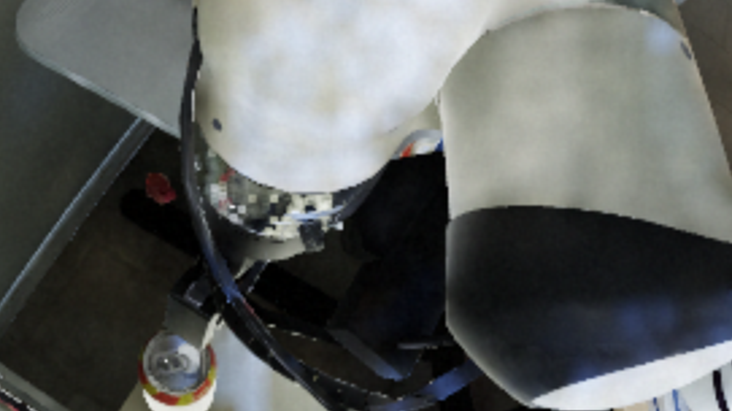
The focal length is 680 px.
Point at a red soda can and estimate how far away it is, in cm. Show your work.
Position in the image: (176, 398)
Endpoints: (137, 363), (213, 391)
Apparent size = √((213 - 137)² + (391 - 363)²) = 81 px
True size ≈ 6.5 cm
Depth = focal length · true size / apparent size = 680 · 6.5 / 81 = 54.6 cm
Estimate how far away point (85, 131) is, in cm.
131.1
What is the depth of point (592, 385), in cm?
17.9
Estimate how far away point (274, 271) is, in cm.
153.0
